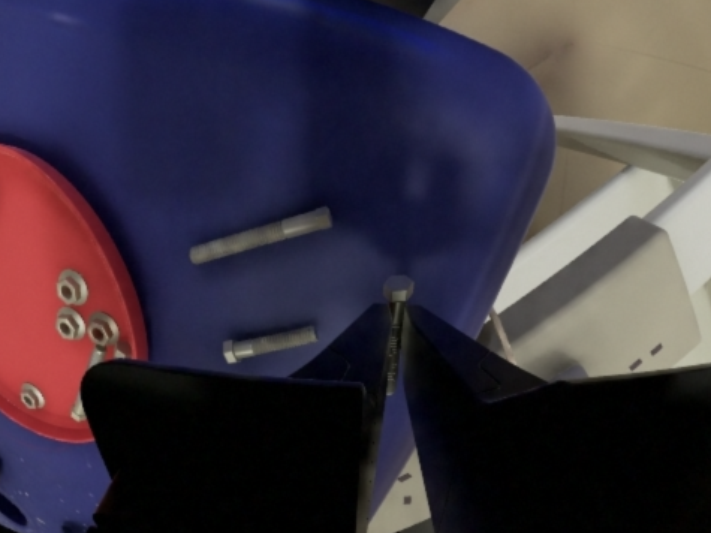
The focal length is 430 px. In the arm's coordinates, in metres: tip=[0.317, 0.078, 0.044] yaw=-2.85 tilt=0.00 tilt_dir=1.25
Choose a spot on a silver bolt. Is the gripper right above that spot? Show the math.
Silver bolt: at (261, 343)
Where the gripper would land: (386, 284)
Gap right in the picture ~ -0.040 m
Gap up in the picture ~ -0.020 m
Picture right, in the arm's axes = (cos(yaw), sin(yaw)) = (cos(-2.85), sin(-2.85)) = (-0.958, -0.287)
Picture up, in the arm's axes = (-sin(yaw), cos(yaw)) = (0.287, -0.958)
Move = gap right * picture right + gap up * picture up = -0.040 * (-0.958, -0.287) + (-0.020) * (0.287, -0.958) = (0.033, 0.031) m
Target = tip + move = (0.317, 0.078) + (0.033, 0.031) = (0.350, 0.109) m
Distance to move = sqrt(0.033**2 + 0.031**2) = 0.045 m
Lined up (within 0.02 m)? 0.045 >= 0.02, so no
